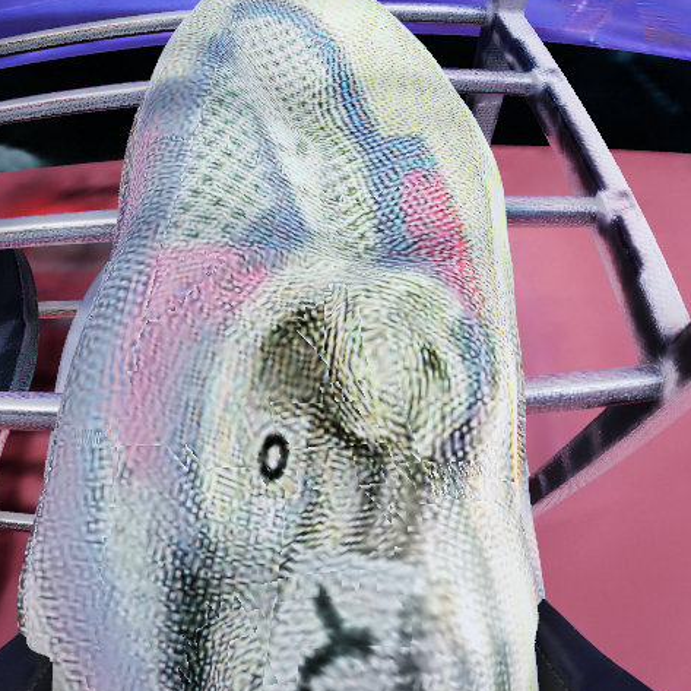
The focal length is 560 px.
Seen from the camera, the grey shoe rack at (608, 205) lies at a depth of 0.17 metres.
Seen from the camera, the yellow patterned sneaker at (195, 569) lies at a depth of 0.08 metres.
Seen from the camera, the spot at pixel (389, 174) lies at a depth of 0.12 metres.
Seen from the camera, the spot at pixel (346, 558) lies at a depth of 0.08 metres.
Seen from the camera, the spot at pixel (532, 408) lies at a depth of 0.15 metres.
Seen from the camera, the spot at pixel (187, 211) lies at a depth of 0.09 metres.
